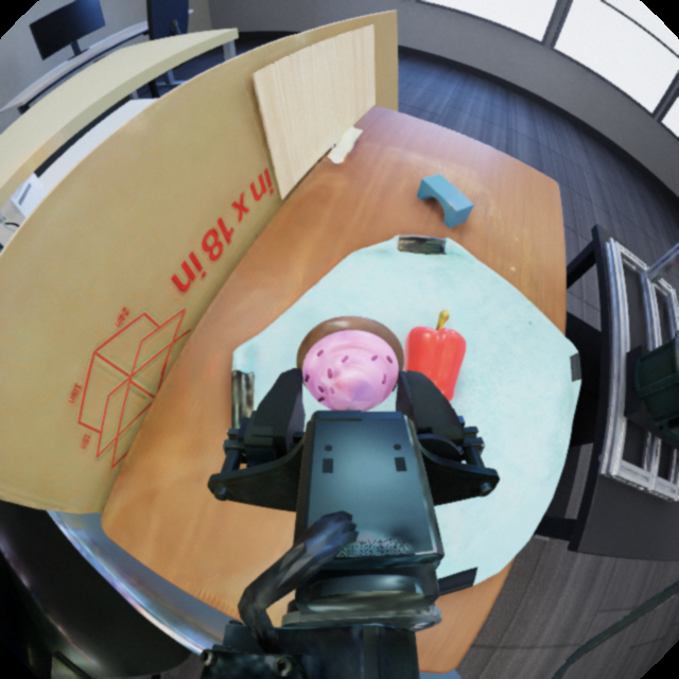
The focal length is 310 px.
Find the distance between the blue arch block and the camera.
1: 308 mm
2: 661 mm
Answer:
1: 308 mm
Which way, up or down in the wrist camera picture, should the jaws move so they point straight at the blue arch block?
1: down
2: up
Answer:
2: up
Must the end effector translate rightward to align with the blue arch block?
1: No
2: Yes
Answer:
2: Yes
